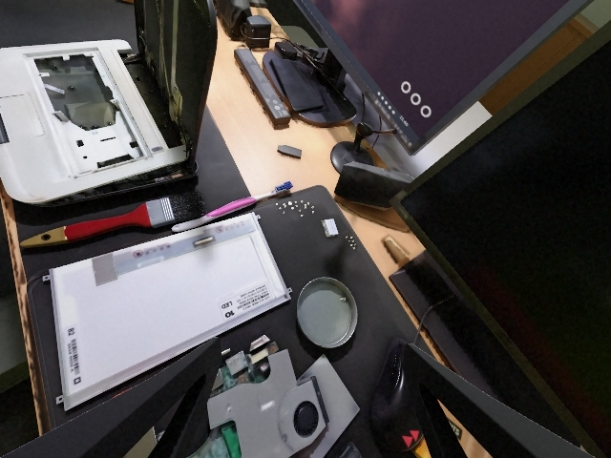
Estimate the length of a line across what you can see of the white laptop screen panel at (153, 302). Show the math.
True span ≈ 14.5 cm
Opposite edges: (127, 248), (179, 353)
Span in the image = √((179 − 127)² + (353 − 248)²) = 117 px
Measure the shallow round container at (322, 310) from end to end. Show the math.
True span ≈ 8.9 cm
Opposite edges: (295, 312), (356, 312)
Span in the image = 356 − 295 = 61 px
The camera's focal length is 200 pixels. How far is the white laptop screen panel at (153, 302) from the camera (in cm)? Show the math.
Distance = focal length × true span / span in the image = 200 × 14.5 / 117 = 24.8 cm
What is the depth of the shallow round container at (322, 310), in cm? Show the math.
Distance = focal length × true span / span in the image = 200 × 8.9 / 61 = 29.2 cm
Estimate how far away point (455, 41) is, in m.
0.27
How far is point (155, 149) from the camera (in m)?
0.29
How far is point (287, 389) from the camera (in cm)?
23.3
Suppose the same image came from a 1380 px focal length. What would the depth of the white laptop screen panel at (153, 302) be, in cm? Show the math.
Distance = focal length × true span / span in the image = 1380 × 14.5 / 117 = 171.0 cm
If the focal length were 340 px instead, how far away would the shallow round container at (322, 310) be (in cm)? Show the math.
Distance = focal length × true span / span in the image = 340 × 8.9 / 61 = 49.6 cm
